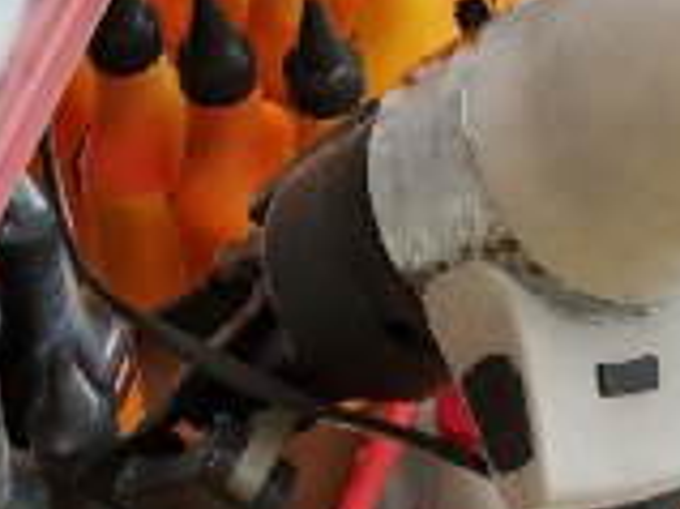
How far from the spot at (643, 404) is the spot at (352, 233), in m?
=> 0.09
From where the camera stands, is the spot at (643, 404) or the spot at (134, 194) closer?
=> spot at (643, 404)
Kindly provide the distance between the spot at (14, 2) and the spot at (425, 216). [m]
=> 0.12
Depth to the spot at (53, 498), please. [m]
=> 1.91
